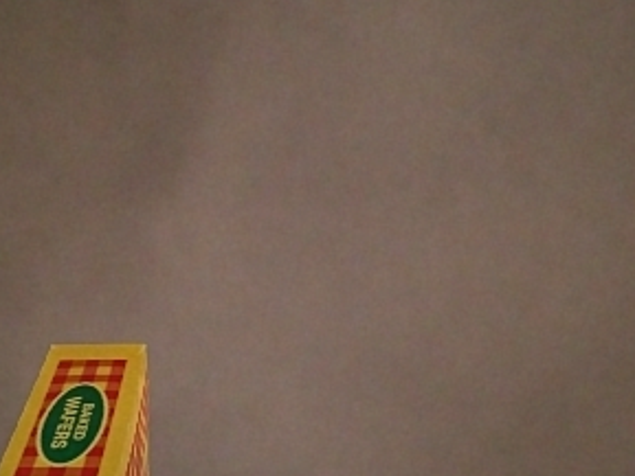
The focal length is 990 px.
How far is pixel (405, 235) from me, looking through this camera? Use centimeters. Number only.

57.0

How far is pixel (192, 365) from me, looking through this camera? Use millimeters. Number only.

607

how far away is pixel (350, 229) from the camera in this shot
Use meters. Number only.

0.566

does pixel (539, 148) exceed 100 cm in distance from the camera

Nope

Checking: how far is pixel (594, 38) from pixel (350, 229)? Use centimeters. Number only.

16.4

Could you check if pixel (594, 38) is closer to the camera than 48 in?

Yep

